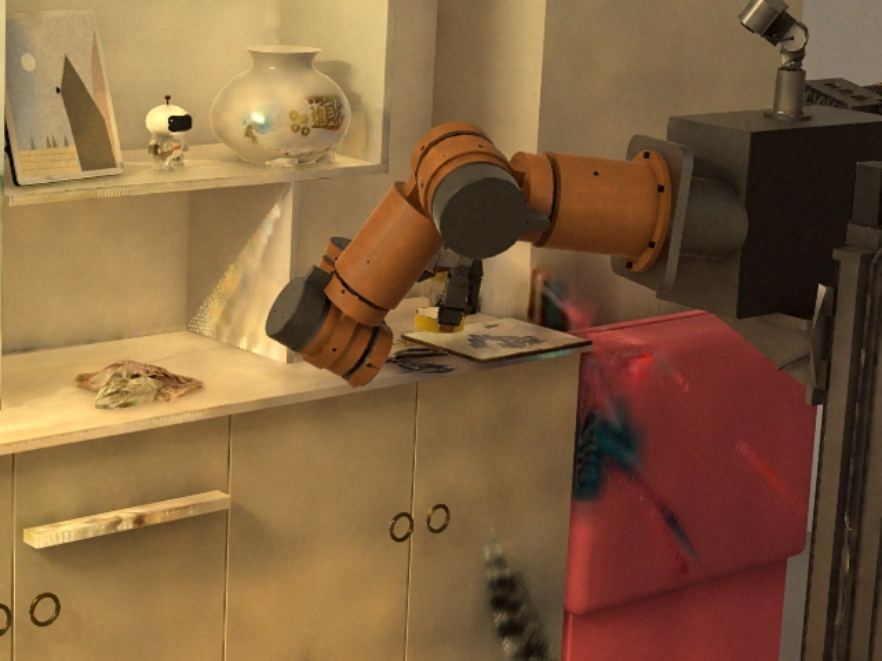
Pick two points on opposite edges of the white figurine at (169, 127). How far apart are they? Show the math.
True size ≈ 11.4 cm
Edges: (169, 95), (169, 169)
Size in pixels = 169 − 95 = 74 px
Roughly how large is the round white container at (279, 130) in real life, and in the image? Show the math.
True size ≈ 21.8 cm
Edges: (212, 106), (348, 106)
Size in pixels = 348 − 212 = 136 px
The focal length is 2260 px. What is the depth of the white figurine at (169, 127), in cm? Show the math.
Distance = focal length × true size ÷ size in pixels = 2260 × 11.4 ÷ 74 = 348.2 cm
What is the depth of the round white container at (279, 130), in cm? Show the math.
Distance = focal length × true size ÷ size in pixels = 2260 × 21.8 ÷ 136 = 362.3 cm
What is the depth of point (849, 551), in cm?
315.2
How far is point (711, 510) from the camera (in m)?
4.170
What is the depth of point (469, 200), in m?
2.961
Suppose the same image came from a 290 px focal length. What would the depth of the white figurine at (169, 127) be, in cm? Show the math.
Distance = focal length × true size ÷ size in pixels = 290 × 11.4 ÷ 74 = 44.7 cm
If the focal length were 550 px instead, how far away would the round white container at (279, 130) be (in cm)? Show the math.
Distance = focal length × true size ÷ size in pixels = 550 × 21.8 ÷ 136 = 88.2 cm
